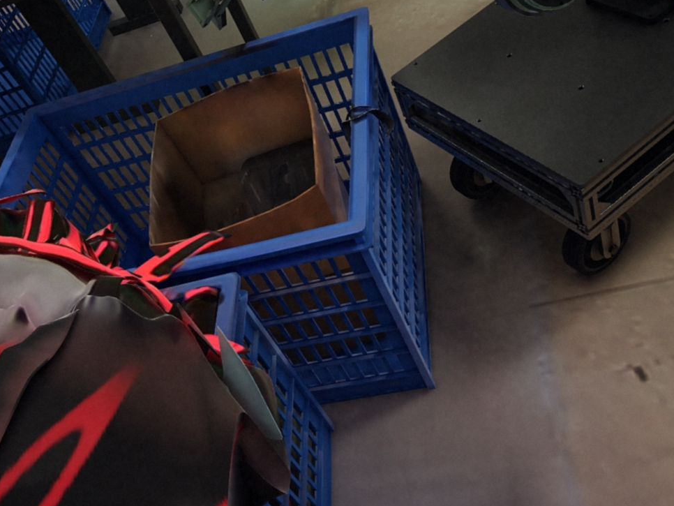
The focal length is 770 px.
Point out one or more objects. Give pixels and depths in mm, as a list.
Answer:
- blue plastic crate (390, 265): 1366 mm

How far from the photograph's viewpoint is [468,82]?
1502 millimetres

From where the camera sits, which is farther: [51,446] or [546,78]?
[546,78]

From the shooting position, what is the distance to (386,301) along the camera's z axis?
51.53 inches

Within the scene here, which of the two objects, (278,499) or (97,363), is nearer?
(97,363)

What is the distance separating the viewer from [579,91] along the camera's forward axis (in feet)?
4.525

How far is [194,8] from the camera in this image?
925 millimetres

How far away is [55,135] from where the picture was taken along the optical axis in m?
1.820

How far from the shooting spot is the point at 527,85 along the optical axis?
1.437 metres

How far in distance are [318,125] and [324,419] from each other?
0.569m

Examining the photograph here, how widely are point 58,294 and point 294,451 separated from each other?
1.859 ft

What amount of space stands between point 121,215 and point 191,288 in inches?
34.65

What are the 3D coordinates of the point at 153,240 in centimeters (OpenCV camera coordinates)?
(-32.5, -2.2, 137.7)

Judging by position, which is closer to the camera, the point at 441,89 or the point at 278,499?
the point at 278,499

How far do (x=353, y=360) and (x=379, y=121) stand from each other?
1.618ft

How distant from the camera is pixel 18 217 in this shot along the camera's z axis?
1.248 m

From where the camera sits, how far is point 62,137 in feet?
5.984

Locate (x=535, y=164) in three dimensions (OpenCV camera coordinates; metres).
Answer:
(0.338, -0.151, 1.315)
